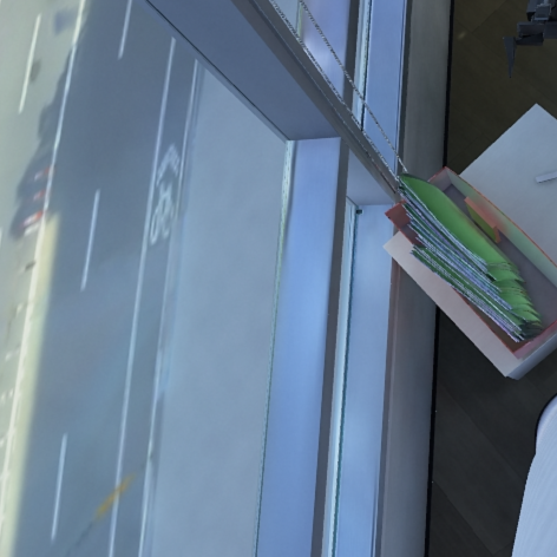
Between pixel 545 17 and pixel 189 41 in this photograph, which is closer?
pixel 189 41

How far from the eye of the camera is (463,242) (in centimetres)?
115.8

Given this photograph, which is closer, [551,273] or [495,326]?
[551,273]

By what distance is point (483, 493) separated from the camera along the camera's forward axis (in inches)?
81.13

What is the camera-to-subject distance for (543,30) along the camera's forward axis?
1.296 metres

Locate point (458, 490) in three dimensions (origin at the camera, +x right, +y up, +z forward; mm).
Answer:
(594, -698, 2091)

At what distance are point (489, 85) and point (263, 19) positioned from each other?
5.461ft

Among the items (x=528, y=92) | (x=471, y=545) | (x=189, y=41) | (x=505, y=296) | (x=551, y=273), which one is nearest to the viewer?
(x=189, y=41)

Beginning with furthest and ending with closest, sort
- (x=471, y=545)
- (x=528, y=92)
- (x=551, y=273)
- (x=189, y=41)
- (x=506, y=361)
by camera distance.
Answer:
(x=528, y=92)
(x=471, y=545)
(x=506, y=361)
(x=551, y=273)
(x=189, y=41)

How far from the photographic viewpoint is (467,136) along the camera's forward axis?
226.8 cm

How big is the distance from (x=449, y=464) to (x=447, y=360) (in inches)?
13.54

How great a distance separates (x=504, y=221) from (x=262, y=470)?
2.174ft

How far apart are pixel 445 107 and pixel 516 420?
1119 mm

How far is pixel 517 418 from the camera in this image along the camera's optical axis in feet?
6.752

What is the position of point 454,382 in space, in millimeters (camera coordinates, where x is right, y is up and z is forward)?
(598, -354, 2149)

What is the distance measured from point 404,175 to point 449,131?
118.2cm

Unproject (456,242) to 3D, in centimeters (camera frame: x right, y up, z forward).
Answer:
(32.6, 6.6, 116.5)

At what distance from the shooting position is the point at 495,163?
1452 mm

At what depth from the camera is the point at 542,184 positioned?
4.611 feet

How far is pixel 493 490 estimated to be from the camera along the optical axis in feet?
6.727

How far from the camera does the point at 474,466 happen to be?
6.835 feet

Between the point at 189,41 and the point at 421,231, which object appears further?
the point at 421,231

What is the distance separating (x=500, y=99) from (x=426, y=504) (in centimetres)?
142.1
